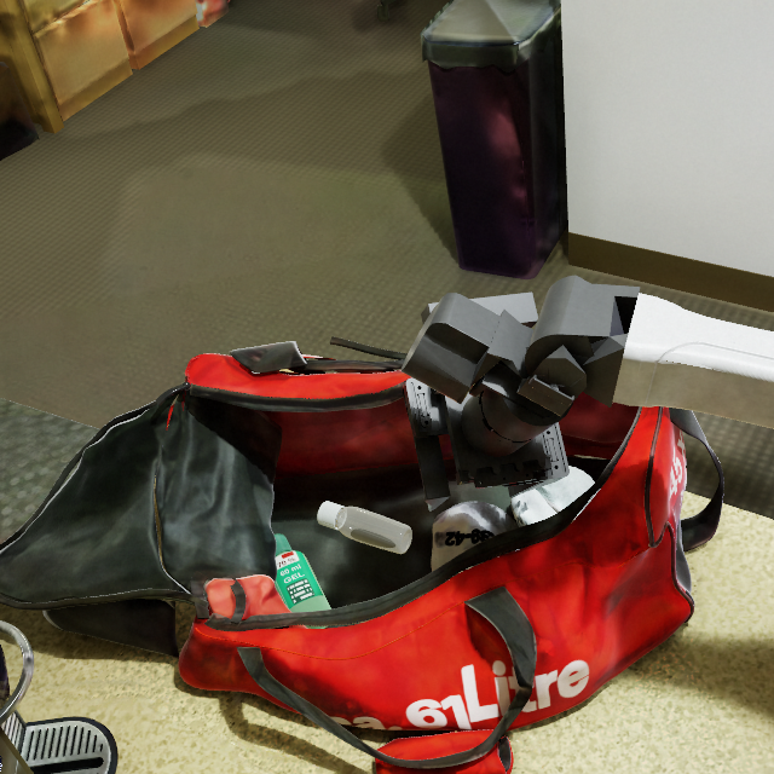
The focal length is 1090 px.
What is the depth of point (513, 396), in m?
0.785
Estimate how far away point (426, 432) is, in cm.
89.5
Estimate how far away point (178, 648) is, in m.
1.025
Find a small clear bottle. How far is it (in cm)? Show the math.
Location: (398, 535)
Edges: (336, 517), (410, 542)
Apparent size = sqrt((410 - 336)**2 + (542 - 517)**2) = 78 px
Actual size ~ 7.8 cm
Depth = focal length * actual size / apparent size = 1090 * 7.8 / 78 = 109.0 cm
